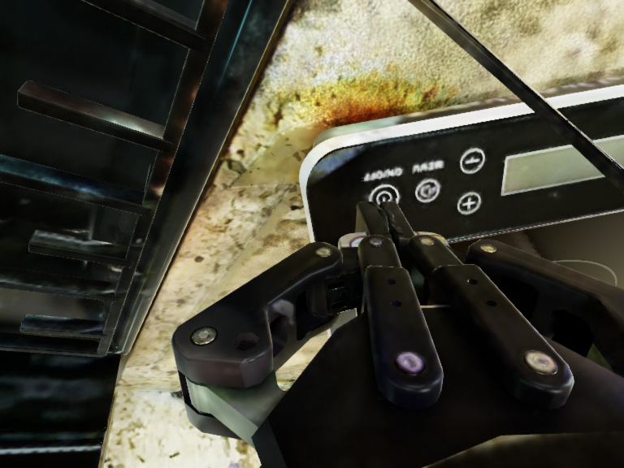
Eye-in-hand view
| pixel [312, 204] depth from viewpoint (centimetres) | 19.7 |
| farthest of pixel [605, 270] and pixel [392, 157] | pixel [605, 270] |
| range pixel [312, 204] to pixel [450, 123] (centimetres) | 8.1 |
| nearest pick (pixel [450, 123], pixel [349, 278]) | pixel [349, 278] |
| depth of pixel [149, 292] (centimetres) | 29.9 |
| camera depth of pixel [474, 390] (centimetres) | 7.3 |
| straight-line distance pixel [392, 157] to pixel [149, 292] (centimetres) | 22.3 |
